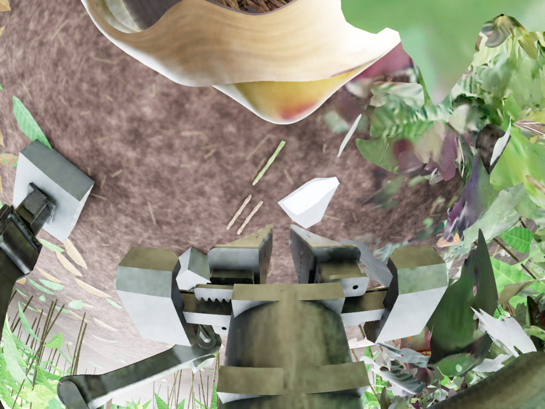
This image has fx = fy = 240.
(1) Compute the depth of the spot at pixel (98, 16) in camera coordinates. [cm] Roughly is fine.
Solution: 9 centimeters.
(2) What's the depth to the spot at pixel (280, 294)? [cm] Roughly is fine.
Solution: 10 centimeters.
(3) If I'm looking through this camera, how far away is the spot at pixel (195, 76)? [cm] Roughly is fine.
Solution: 16 centimeters.
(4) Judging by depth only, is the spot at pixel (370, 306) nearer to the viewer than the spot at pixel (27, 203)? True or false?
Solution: True.
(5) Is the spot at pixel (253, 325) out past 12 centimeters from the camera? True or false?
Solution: False.
